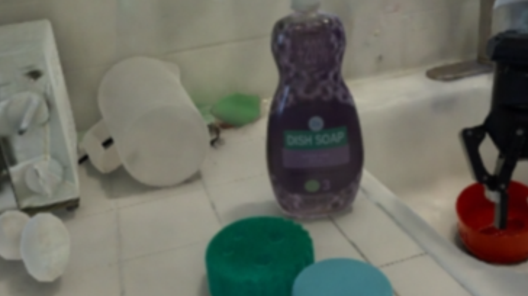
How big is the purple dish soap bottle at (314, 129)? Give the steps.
Actual size ≈ 21.8 cm
Edge pixels: (314, 9), (314, 217)
Apparent size = 217 - 9 = 208 px
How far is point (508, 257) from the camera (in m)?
0.773
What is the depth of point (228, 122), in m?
0.809
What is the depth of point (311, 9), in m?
0.492
